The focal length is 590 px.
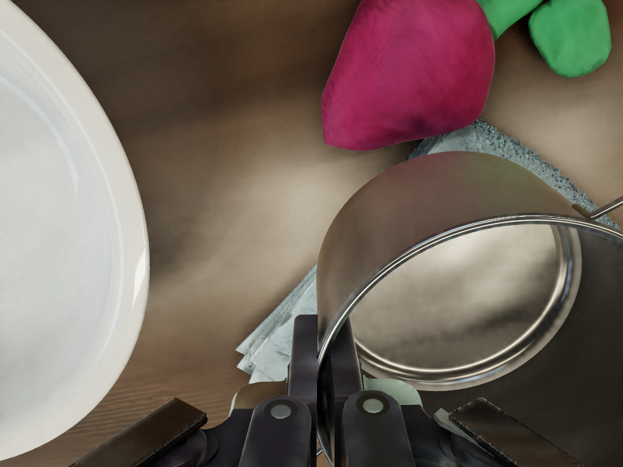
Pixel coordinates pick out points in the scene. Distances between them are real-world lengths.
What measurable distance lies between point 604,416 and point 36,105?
0.24 metres

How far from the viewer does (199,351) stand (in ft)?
0.99

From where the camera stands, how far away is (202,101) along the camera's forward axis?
0.839ft

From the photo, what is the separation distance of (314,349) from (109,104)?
169 millimetres

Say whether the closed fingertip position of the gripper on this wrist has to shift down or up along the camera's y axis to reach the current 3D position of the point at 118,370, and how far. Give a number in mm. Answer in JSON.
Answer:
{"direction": "down", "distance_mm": 21}

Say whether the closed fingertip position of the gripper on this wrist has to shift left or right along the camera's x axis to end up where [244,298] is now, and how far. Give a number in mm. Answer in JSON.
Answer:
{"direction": "left", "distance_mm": 36}

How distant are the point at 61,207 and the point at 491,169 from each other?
196 millimetres

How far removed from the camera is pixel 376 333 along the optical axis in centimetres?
21.2

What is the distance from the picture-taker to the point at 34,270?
11.08 inches

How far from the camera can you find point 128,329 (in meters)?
0.22

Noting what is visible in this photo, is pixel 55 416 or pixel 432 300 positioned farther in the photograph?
pixel 55 416

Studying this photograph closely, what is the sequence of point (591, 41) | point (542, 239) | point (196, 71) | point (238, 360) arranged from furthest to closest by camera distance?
1. point (238, 360)
2. point (196, 71)
3. point (591, 41)
4. point (542, 239)

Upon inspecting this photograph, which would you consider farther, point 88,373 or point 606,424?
point 88,373

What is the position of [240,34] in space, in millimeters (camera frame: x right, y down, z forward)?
(-30, -83, 245)

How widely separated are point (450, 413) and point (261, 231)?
0.574 ft

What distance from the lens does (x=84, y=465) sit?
102 mm

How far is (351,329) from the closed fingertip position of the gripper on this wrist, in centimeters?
1.6

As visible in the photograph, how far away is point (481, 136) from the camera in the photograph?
0.24 m

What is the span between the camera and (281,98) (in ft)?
0.83

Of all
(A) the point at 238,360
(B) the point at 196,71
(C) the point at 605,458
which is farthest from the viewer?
(A) the point at 238,360

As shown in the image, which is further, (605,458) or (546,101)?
(546,101)

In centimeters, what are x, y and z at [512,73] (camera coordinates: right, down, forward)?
(8.5, -6.8, 24.8)

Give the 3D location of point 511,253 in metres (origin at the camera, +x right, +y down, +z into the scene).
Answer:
(0.068, 0.007, 0.201)

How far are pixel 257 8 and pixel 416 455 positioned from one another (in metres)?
0.19

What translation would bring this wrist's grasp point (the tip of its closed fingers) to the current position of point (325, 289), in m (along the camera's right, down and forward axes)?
(0.001, -0.015, 0.002)

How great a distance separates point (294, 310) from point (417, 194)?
5.09 inches

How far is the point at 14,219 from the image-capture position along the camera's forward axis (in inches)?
10.75
